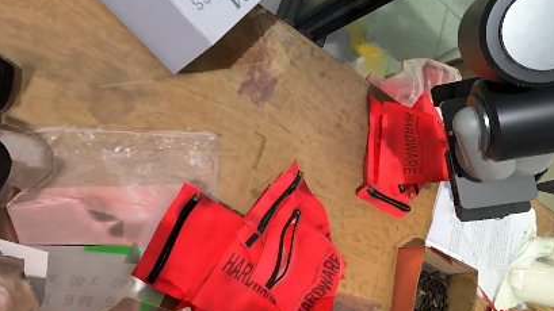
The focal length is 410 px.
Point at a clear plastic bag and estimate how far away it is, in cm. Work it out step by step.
Position in the image: (103, 172)
Endpoints: (95, 244), (99, 140)
Size in the image = sqrt((99 - 95)^2 + (244 - 140)^2) = 104 px
True size ≈ 11.5 cm
Distance from the camera = focal length * true size / size in the image = 410 * 11.5 / 104 = 45.3 cm
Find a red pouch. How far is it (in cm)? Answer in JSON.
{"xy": [312, 283], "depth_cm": 50.6}
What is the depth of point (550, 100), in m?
0.251
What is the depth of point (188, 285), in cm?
48.9
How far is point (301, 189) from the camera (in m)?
0.533
